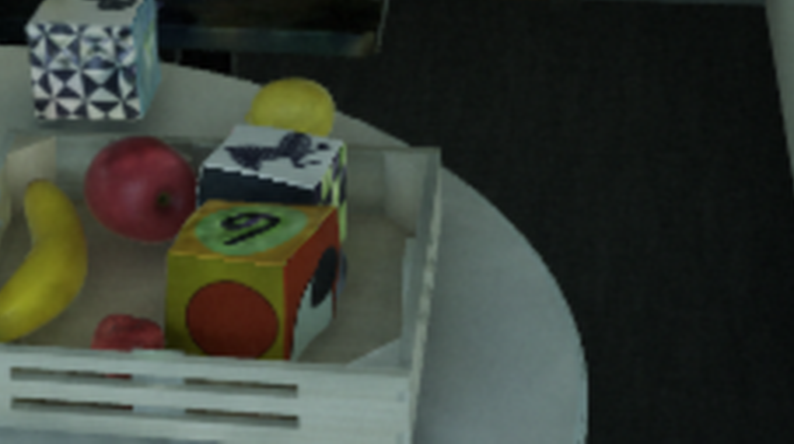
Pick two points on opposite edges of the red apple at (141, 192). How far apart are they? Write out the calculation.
Actual span ≈ 6.8 cm
Endpoints: (141, 136), (141, 240)
Apparent span = 240 - 136 = 104 px
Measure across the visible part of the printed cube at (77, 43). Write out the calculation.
Actual span ≈ 9.7 cm
Endpoints: (27, 43), (157, 43)
Apparent span = 157 - 27 = 130 px
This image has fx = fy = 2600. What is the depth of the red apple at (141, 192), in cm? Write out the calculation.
Depth = focal length × actual span / apparent span = 2600 × 6.8 / 104 = 170.0 cm
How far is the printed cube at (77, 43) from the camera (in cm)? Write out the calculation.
Depth = focal length × actual span / apparent span = 2600 × 9.7 / 130 = 194.0 cm
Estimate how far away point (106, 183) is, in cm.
170.3
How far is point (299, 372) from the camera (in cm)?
150.0
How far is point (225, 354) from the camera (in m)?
1.573
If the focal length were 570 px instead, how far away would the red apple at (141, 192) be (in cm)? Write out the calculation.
Depth = focal length × actual span / apparent span = 570 × 6.8 / 104 = 37.3 cm
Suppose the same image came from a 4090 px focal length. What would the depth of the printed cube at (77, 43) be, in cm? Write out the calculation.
Depth = focal length × actual span / apparent span = 4090 × 9.7 / 130 = 305.2 cm
